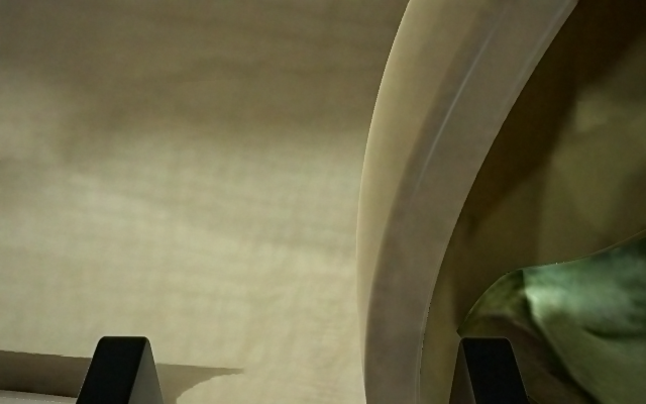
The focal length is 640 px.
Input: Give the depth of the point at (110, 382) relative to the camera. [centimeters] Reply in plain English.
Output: The range from the camera to the point at (110, 382) is 8.9 centimeters.
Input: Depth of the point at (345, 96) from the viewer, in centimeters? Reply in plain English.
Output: From the lens, the point at (345, 96) is about 22.0 centimeters away.
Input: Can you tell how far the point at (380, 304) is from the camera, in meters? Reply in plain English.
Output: Along the camera's viewing axis, the point at (380, 304) is 0.099 meters out.
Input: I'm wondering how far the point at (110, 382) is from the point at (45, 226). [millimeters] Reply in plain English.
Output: From the point at (45, 226) to the point at (110, 382) it is 166 millimeters.
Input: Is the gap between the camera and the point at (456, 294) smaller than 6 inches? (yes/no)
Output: no
